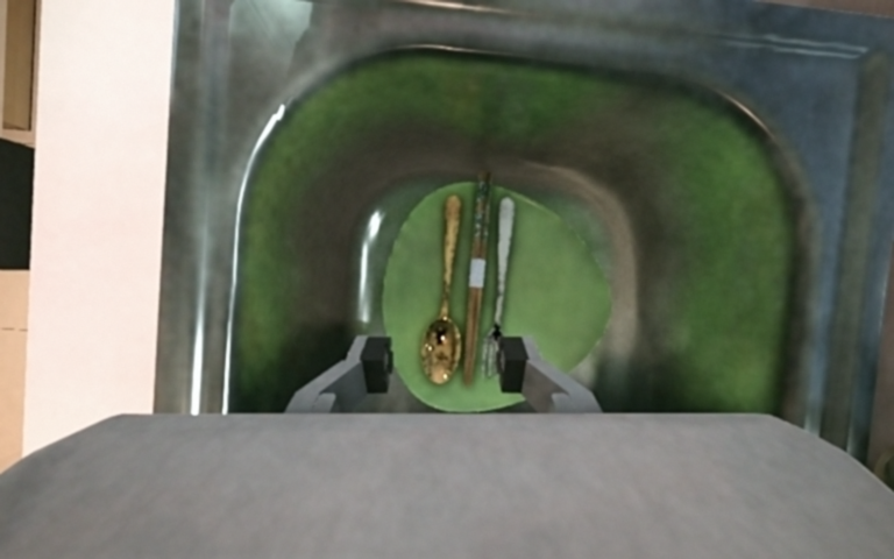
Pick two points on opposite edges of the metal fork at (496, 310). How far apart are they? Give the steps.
Physical span ≈ 19.2 cm
Opposite edges: (488, 378), (510, 198)
Span in the image = √((510 - 488)² + (378 - 198)²) = 181 px
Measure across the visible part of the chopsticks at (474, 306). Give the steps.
Physical span ≈ 22.0 cm
Opposite edges: (467, 385), (486, 173)
Span in the image = √((486 - 467)² + (385 - 173)²) = 213 px
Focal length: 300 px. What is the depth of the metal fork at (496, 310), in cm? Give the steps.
Depth = focal length · physical span / span in the image = 300 · 19.2 / 181 = 31.8 cm
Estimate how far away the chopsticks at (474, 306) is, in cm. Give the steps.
Depth = focal length · physical span / span in the image = 300 · 22.0 / 213 = 31.0 cm
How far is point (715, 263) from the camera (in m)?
0.244
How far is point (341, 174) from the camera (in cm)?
26.3
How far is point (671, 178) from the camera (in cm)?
25.5
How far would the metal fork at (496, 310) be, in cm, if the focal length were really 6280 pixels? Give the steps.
Depth = focal length · physical span / span in the image = 6280 · 19.2 / 181 = 666.2 cm
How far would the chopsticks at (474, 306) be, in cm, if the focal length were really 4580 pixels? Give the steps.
Depth = focal length · physical span / span in the image = 4580 · 22.0 / 213 = 473.1 cm
